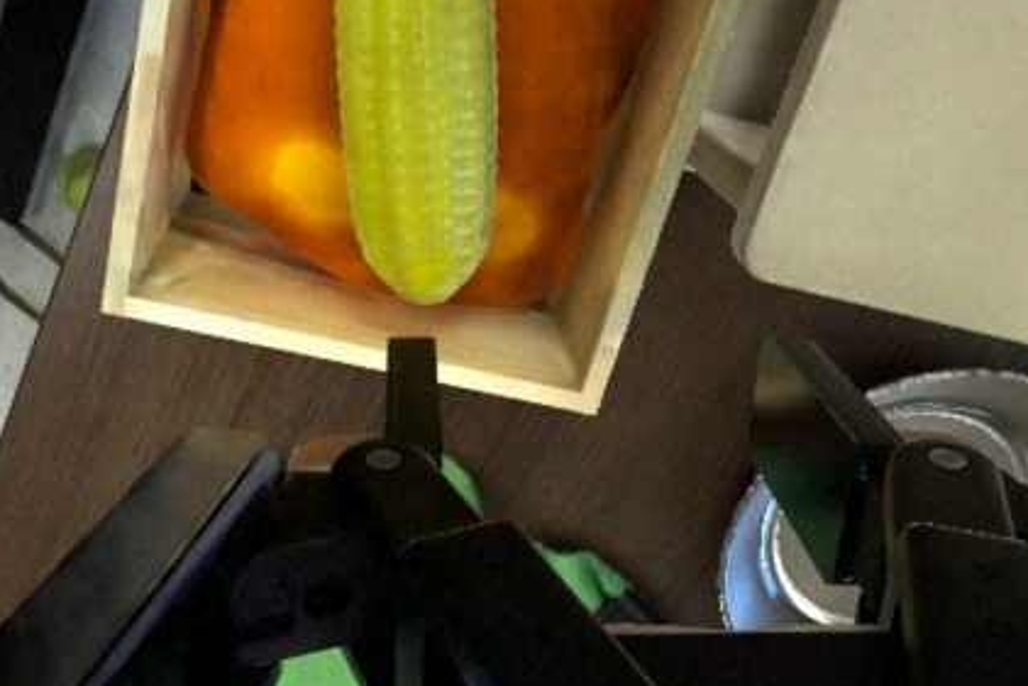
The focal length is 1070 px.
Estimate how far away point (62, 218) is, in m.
1.034
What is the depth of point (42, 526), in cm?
36.0
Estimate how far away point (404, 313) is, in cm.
26.4
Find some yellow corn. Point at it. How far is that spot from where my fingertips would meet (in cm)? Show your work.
Where the fingertips would meet: pixel (592, 382), depth ≈ 17.3 cm
Yellow corn: pixel (421, 133), depth ≈ 21.5 cm
Forward = object depth - fingertip depth = 21.5 - 17.3 = 4.2 cm
Right of the fingertips ≈ -2.8 cm
Down from the fingertips ≈ -4.9 cm
Distance = sqrt(forward^2 + right^2 + down^2) = sqrt(4.2^2 + (-2.8)^2 + (-4.9)^2) = 7.0 cm
